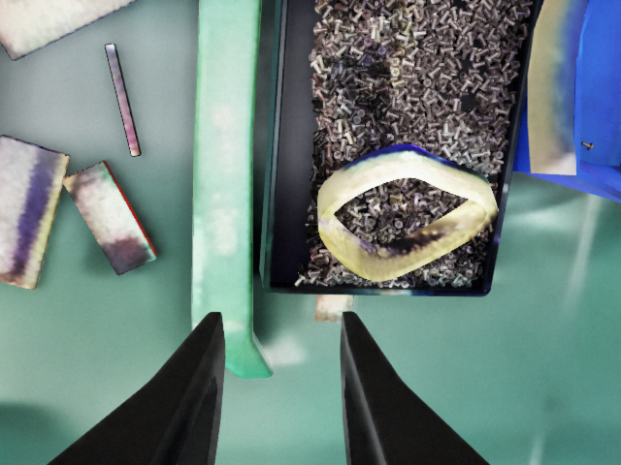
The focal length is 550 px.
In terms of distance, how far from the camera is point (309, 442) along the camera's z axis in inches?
11.25

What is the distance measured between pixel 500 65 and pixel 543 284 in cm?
11.9

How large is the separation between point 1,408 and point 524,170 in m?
0.259

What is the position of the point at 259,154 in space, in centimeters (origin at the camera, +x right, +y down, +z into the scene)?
(-2.2, -3.4, 24.0)

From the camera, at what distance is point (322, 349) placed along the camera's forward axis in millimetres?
272

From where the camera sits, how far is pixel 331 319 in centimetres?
26.5

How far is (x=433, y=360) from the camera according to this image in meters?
0.284

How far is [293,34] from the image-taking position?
8.38 inches

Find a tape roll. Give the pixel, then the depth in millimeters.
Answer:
[379,267], 227 millimeters

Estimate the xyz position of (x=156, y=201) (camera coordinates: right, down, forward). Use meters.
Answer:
(-0.067, -0.013, 0.238)

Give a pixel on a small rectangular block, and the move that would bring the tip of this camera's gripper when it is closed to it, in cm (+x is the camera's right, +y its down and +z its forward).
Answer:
(88, 184), offset (-8.5, -4.4, 9.2)

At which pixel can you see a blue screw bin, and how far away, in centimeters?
(590,85), 25.2 centimeters

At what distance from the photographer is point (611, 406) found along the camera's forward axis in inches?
12.29

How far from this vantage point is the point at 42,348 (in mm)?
248

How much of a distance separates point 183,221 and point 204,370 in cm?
14.3

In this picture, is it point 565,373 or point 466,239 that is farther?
point 565,373

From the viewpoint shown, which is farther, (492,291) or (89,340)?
(492,291)

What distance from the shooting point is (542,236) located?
274 millimetres

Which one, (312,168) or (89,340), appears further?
(89,340)

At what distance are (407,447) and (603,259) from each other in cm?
24.7

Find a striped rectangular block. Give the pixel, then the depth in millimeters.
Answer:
(18, 166), 221 millimeters
